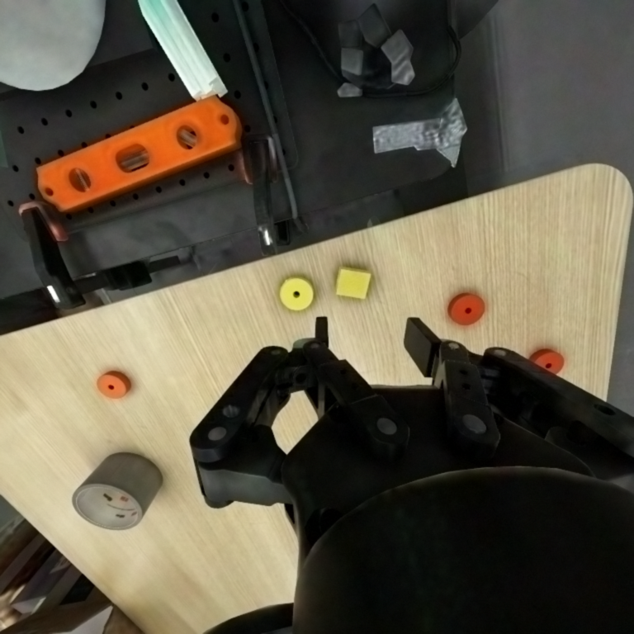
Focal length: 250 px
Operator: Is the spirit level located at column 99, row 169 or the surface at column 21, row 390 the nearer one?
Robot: Of the surface at column 21, row 390 and the spirit level located at column 99, row 169, the one nearer the lens is the spirit level located at column 99, row 169.
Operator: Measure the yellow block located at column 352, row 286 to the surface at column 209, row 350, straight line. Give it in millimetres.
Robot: The straight-line distance between the yellow block located at column 352, row 286 and the surface at column 209, row 350 is 192 mm.
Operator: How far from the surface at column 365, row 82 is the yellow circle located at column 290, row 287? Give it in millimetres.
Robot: Measured in 3D, the distance from the yellow circle located at column 290, row 287 to the surface at column 365, row 82 is 188 mm.
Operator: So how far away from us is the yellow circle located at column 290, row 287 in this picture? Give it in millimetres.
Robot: Looking through the camera, the yellow circle located at column 290, row 287 is about 272 mm away.
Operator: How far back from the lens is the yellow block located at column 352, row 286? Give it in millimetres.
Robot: As far as I can tell, the yellow block located at column 352, row 286 is 264 mm from the camera.
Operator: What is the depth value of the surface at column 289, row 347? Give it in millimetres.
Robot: The distance between the lens and the surface at column 289, row 347 is 309 mm.
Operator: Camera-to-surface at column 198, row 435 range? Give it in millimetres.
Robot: Looking through the camera, the surface at column 198, row 435 is about 73 mm away.
